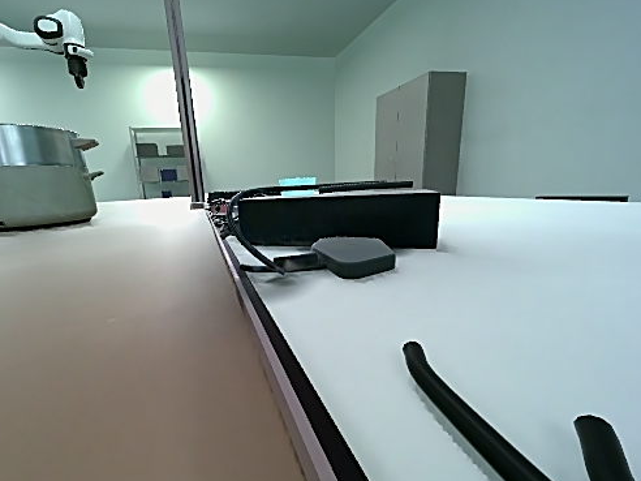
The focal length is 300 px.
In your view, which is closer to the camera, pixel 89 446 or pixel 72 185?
pixel 89 446

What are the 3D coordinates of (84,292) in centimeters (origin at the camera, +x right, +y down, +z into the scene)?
(-18.1, 4.0, 19.4)

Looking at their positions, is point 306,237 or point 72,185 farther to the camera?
point 72,185

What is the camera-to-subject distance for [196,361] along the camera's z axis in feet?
0.384

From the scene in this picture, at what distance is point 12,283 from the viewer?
8.35 inches

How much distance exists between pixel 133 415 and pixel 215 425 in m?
0.029

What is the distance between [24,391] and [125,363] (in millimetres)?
36

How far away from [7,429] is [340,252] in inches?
8.34

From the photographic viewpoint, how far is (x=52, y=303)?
17.3cm

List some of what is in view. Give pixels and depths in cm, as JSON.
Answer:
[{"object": "grey adapter", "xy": [340, 252], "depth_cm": 24.8}, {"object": "grey pot", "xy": [39, 198], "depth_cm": 52.8}, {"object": "big black adapter", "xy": [351, 219], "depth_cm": 31.5}]

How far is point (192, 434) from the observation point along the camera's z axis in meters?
0.081

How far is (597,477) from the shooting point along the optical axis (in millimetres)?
71

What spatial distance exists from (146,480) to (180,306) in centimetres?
11.7

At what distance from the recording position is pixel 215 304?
0.581 ft

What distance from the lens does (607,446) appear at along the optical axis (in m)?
0.077

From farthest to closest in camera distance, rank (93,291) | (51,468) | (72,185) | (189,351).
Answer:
(72,185), (93,291), (189,351), (51,468)

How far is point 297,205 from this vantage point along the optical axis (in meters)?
0.321

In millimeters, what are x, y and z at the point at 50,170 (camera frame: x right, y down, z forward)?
(-580, -149, 543)
